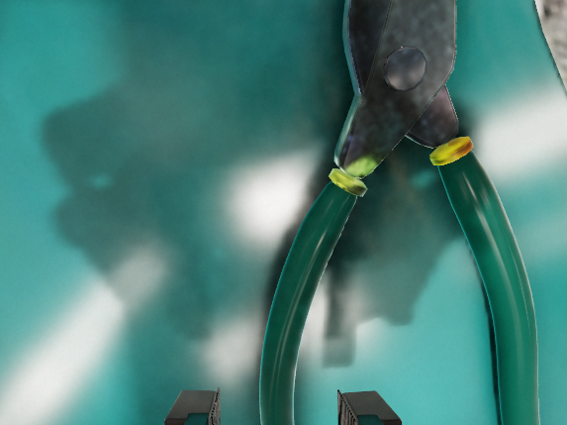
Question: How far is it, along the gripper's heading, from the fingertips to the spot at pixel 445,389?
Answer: 2.2 cm.

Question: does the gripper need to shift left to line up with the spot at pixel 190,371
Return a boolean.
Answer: True

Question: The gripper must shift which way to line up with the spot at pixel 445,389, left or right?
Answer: Right.

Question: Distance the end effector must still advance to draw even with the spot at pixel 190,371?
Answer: 2.0 cm.

